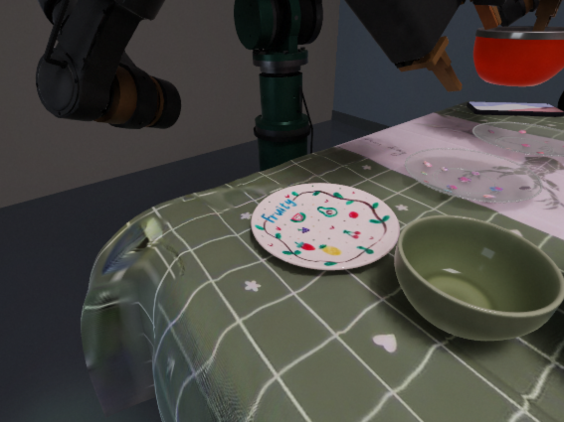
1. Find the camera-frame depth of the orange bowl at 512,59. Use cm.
around 38.3 centimetres
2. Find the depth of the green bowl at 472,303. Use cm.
around 21.5 centimetres
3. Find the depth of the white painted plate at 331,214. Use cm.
around 31.5 centimetres
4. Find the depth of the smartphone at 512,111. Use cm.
around 58.9 centimetres
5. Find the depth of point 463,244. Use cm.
around 23.6 centimetres
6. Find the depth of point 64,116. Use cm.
around 29.7 centimetres
